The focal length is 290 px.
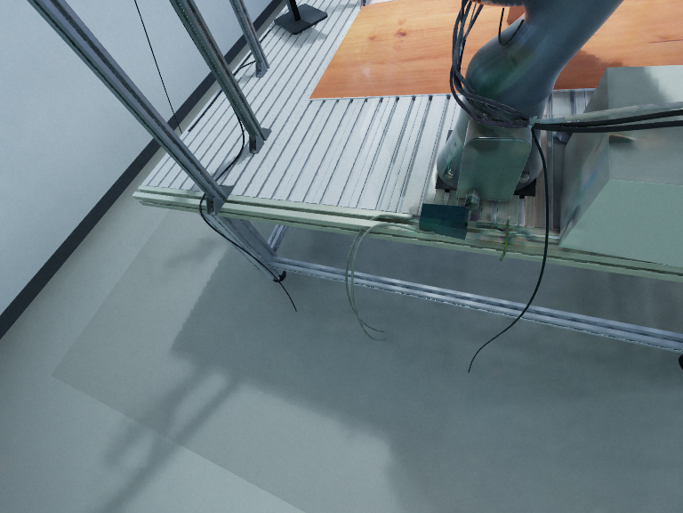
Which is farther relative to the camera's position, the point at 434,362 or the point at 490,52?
the point at 434,362

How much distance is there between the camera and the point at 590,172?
418 mm

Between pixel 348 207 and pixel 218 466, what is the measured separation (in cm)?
115.2

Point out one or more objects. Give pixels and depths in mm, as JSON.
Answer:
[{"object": "dark rectangular box", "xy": [446, 222], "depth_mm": 524}, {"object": "thick pale cable", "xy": [626, 110], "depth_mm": 353}]

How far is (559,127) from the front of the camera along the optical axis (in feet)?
1.241

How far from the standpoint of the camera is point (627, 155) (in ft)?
1.191

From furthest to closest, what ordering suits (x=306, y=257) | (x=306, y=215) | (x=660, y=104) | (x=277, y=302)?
1. (x=306, y=257)
2. (x=277, y=302)
3. (x=306, y=215)
4. (x=660, y=104)

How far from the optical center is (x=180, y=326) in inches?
58.59

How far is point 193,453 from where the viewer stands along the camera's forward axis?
1.162 m

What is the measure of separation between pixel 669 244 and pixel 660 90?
21.6 cm

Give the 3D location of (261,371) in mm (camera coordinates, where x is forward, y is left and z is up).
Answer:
(1266, 351, -508)

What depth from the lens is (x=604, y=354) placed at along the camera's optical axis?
39.73 inches

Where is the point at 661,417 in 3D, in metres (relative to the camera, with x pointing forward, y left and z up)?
(0.896, -0.997, -0.501)

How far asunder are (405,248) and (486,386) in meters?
0.661

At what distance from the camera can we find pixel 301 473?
3.420 ft

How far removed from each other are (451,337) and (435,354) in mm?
93

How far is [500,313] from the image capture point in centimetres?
101.9

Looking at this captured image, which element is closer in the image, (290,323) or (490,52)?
(490,52)
